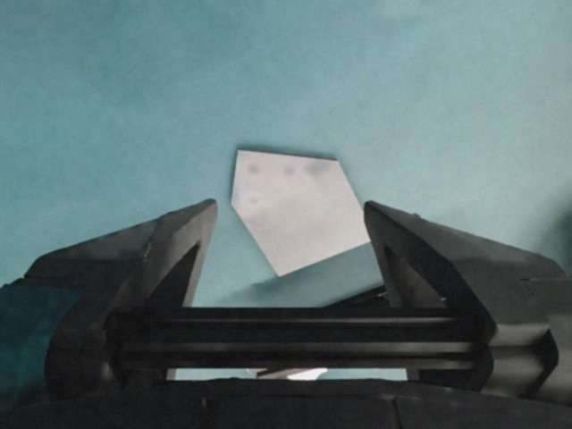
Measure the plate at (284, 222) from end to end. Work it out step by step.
Actual size ≈ 6.7 cm
Edges: (241, 218), (346, 178)
Size in pixels = √((346 - 241)² + (218 - 178)²) = 112 px
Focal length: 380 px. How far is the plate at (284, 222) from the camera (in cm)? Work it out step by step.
Depth = focal length · actual size / size in pixels = 380 · 6.7 / 112 = 22.7 cm
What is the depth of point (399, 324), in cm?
9.0
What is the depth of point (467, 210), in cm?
23.4
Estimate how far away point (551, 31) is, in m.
0.176
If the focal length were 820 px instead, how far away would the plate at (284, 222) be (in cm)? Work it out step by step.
Depth = focal length · actual size / size in pixels = 820 · 6.7 / 112 = 49.1 cm
